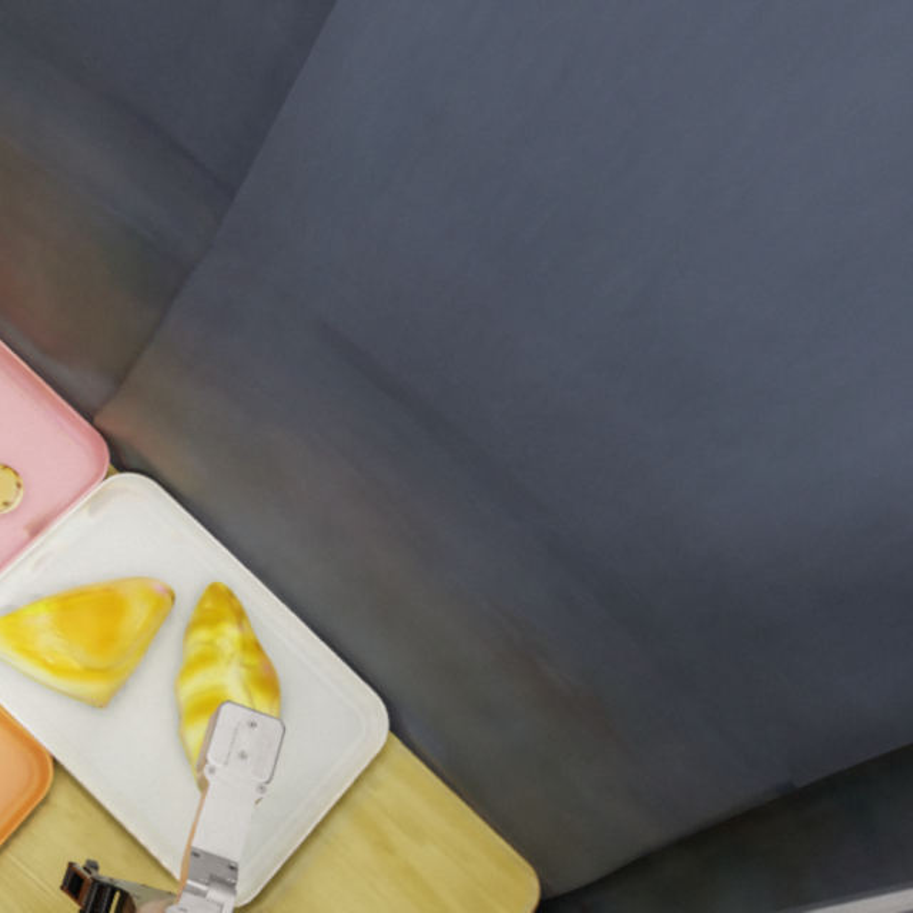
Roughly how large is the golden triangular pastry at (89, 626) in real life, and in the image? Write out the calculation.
Actual size ≈ 9.2 cm
Endpoints: (39, 597), (143, 657)
Size in pixels = √((143 − 39)² + (657 − 597)²) = 120 px
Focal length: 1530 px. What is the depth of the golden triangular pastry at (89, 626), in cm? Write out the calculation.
Depth = focal length × actual size ÷ size in pixels = 1530 × 9.2 ÷ 120 = 117.3 cm
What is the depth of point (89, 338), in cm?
117.6
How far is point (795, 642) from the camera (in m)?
0.821
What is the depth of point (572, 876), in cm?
117.7
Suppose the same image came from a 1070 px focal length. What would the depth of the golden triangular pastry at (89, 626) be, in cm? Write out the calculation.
Depth = focal length × actual size ÷ size in pixels = 1070 × 9.2 ÷ 120 = 82.0 cm
